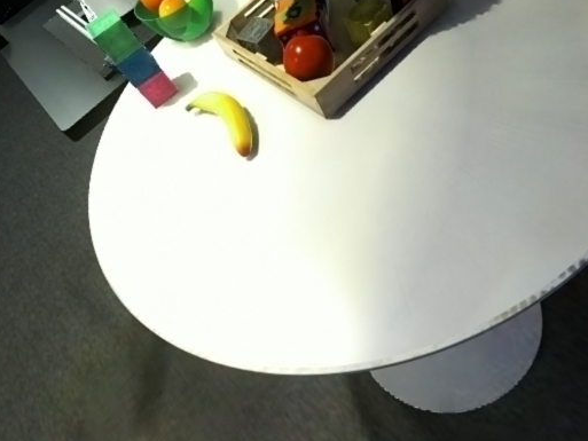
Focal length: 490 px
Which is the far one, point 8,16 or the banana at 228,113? point 8,16
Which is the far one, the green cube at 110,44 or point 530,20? green cube at 110,44
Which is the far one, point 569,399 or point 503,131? point 569,399
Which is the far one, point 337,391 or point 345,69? point 337,391
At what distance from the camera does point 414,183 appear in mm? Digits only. 596
